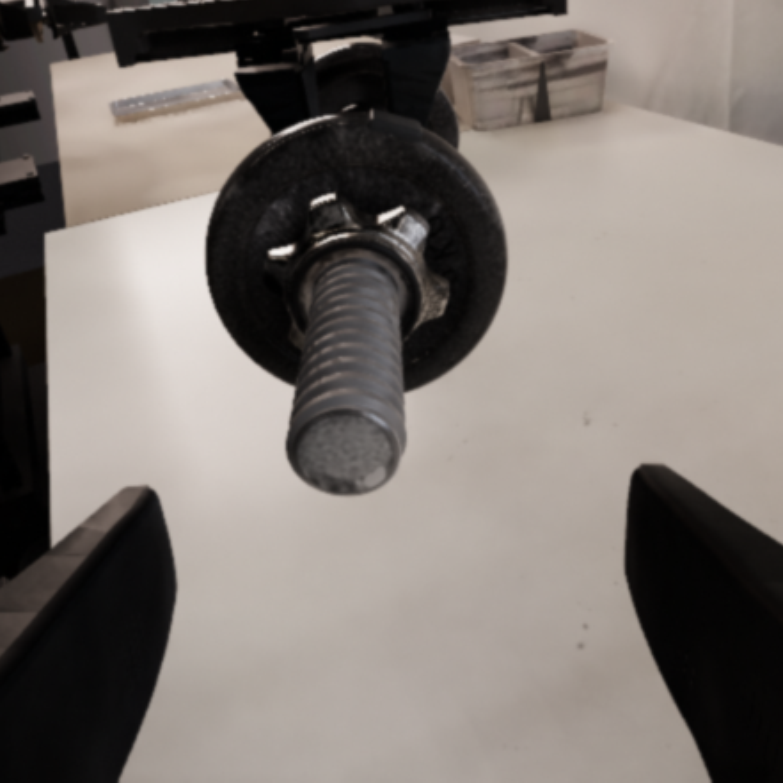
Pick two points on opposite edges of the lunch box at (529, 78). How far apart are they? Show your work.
Physical size ≈ 20.3 cm
Edge pixels: (452, 91), (606, 67)
Apparent size = sqrt((606 - 452)^2 + (91 - 67)^2) = 156 px
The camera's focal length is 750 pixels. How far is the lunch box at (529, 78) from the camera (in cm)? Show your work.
Depth = focal length * physical size / apparent size = 750 * 20.3 / 156 = 97.6 cm
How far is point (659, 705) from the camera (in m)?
0.282
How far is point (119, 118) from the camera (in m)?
1.275
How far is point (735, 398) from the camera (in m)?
0.435
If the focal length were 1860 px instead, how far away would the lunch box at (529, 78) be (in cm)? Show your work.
Depth = focal length * physical size / apparent size = 1860 * 20.3 / 156 = 242.0 cm
